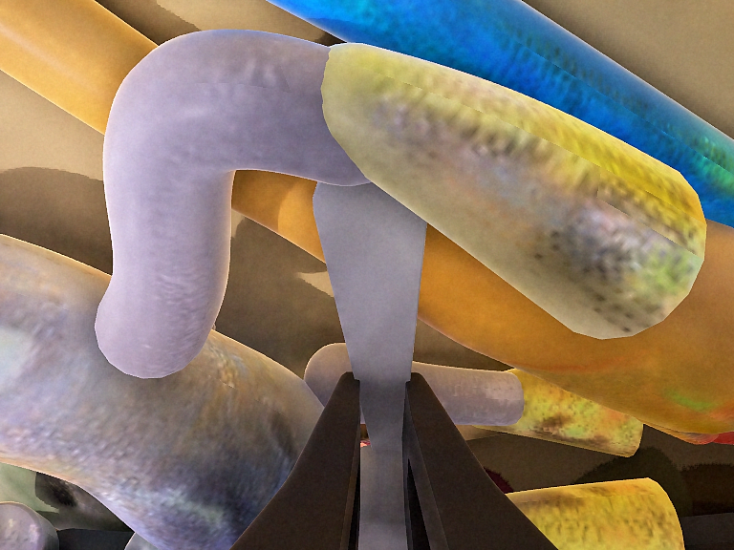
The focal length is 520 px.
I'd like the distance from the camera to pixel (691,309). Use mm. 77 mm
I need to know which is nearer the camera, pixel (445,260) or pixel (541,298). pixel (541,298)
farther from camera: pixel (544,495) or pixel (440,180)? pixel (544,495)
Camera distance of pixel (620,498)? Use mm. 119 mm
